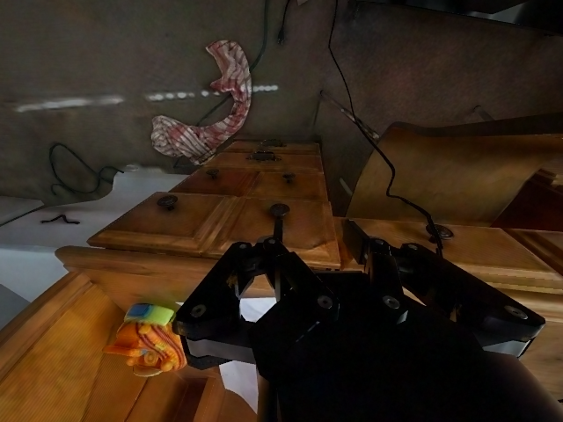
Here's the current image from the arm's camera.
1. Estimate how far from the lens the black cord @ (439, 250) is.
19.8 cm
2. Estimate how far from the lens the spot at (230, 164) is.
50.0 cm
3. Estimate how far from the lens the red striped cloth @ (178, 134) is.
79.7 cm
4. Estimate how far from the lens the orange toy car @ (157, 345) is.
22.5 cm
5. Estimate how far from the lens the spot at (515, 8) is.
43.5 cm
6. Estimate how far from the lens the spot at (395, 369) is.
3.6 cm
